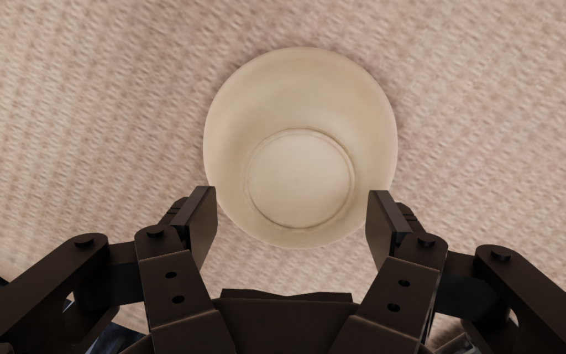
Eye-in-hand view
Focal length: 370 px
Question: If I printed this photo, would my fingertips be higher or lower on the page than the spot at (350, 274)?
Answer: higher

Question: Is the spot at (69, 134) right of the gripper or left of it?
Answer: left

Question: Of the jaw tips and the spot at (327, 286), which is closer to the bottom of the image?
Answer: the spot at (327, 286)

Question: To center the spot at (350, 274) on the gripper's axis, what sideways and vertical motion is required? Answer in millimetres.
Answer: 40 millimetres to the right and 85 millimetres down

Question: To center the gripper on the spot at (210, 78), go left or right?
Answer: left

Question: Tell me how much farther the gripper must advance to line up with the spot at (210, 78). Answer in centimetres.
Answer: 7.8 centimetres

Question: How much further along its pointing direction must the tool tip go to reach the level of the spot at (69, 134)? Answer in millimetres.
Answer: 79 millimetres

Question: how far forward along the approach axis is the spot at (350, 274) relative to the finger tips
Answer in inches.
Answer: 3.0 inches

